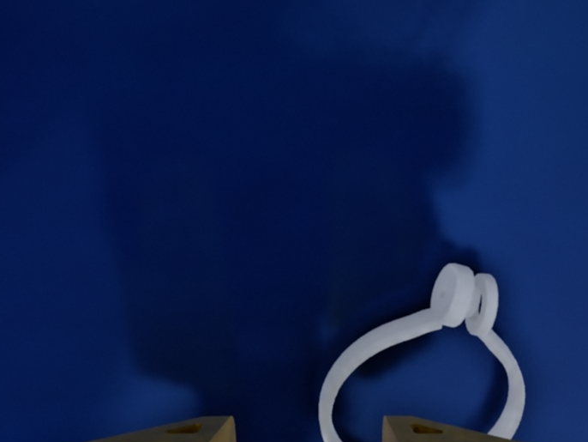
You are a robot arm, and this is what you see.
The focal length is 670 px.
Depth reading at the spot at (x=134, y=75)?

11.3 cm

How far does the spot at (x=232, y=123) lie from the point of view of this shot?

11.6 cm

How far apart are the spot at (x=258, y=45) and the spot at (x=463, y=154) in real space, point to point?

4.0 cm

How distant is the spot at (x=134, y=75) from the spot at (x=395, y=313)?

6.5 cm

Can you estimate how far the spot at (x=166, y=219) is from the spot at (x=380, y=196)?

3.9 cm

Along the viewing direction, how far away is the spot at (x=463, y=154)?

12.0 cm

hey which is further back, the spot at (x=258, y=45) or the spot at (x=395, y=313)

the spot at (x=395, y=313)

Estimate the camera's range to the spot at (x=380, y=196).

12.2 cm

